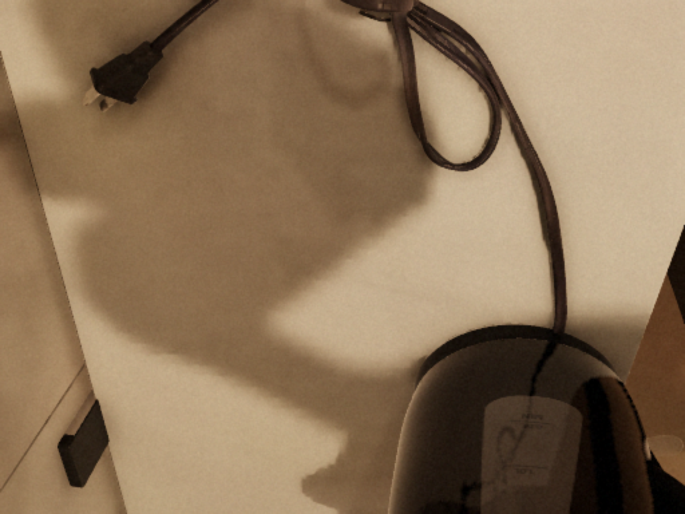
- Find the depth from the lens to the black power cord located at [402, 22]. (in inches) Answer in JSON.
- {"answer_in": 13.4}
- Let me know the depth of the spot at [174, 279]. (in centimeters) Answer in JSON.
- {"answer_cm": 48.5}
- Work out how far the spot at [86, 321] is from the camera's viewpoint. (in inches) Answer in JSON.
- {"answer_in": 20.7}
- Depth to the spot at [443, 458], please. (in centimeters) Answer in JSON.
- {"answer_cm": 38.8}
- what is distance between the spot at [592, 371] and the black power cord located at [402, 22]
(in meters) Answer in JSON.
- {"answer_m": 0.235}
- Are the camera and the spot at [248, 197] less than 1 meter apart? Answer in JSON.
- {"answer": true}
